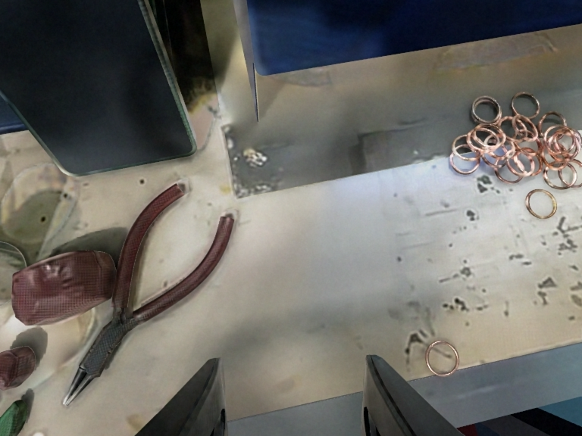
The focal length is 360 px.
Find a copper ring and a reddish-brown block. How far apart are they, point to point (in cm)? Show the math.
Copper ring: at (429, 348), depth ≈ 21.8 cm
Reddish-brown block: at (62, 298), depth ≈ 19.8 cm
Gap in the image plane ≈ 21.0 cm
Depth gap = 21.8 - 19.8 = 2.0 cm
Straight-line distance = √(gap in the image plane² + depth gap²) = √(21.0² + 2.0²) = 21.1 cm
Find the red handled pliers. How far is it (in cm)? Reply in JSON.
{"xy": [144, 313], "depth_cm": 21.0}
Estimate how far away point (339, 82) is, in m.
0.254
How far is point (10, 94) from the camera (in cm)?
18.0
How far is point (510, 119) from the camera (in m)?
0.248
